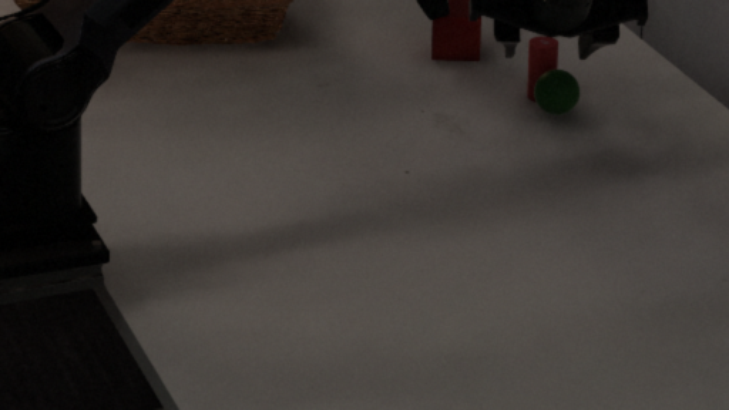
distance from camera to the surface at x=261, y=34: 7.9 ft
line length the green ball at x=564, y=86 to the surface at x=415, y=187: 0.7 ft
depth at the green ball at x=564, y=86: 7.3 ft
distance from the surface at x=721, y=358 to the surface at x=560, y=363: 0.4 ft
depth of the surface at x=349, y=37: 7.9 ft
camera depth of the surface at x=560, y=363: 6.1 ft
the surface at x=39, y=252 z-depth: 6.2 ft
the surface at x=647, y=265 depth: 6.6 ft
